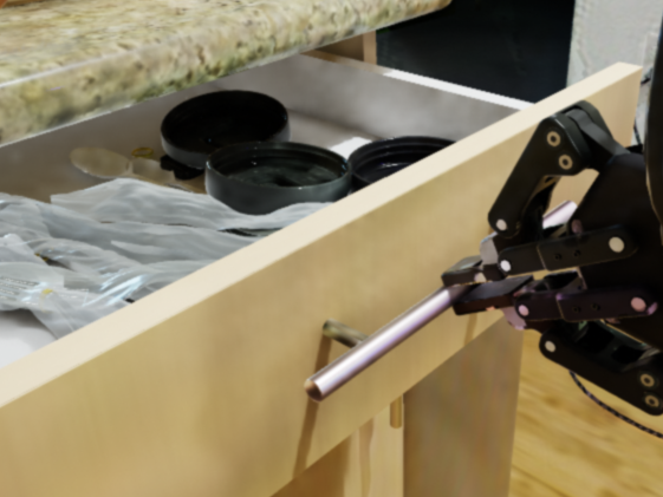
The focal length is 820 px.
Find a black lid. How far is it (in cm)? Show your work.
Location: (251, 187)
Endpoints: (205, 178), (350, 178)
Apparent size = 350 − 205 = 145 px
Physical size ≈ 9.1 cm
Distance = focal length × physical size / apparent size = 820 × 9.1 / 145 = 51.5 cm
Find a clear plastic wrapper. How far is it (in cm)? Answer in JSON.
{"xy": [10, 289], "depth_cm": 42.1}
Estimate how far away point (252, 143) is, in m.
0.571
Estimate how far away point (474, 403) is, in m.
0.965
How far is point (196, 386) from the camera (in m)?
0.311
